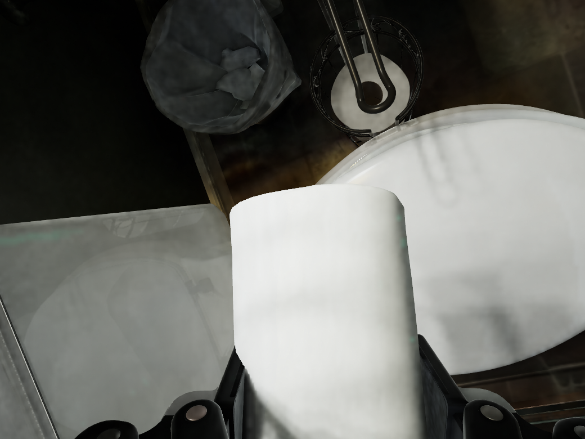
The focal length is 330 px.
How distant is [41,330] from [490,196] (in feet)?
1.517

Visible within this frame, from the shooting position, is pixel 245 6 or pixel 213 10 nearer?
pixel 245 6

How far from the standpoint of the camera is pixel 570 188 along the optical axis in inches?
14.44

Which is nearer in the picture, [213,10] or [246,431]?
[246,431]

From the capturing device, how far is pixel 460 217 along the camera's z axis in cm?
40.5

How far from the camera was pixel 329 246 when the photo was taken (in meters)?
0.099

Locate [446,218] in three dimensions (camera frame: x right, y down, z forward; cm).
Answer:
(19.9, -0.2, 41.1)

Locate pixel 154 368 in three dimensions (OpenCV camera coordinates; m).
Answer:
(-0.129, 0.140, 0.312)

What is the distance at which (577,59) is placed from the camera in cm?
68.0

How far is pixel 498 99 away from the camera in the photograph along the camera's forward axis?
0.733 m

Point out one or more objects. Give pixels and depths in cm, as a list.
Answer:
- trash bin liner [172, 48]: 66.7 cm
- wire tissue holder stand [334, 17]: 23.8 cm
- white tissue roll [336, 378]: 8.8 cm
- crumpled tissue [232, 85]: 73.9 cm

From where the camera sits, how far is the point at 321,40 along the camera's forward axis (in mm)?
835

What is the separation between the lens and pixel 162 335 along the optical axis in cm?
33.4

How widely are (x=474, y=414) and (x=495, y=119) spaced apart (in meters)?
0.444

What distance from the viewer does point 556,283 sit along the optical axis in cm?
38.4

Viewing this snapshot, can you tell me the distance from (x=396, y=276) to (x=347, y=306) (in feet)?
0.065

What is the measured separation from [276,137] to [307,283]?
84.4 cm

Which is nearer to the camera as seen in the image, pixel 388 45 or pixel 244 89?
pixel 244 89
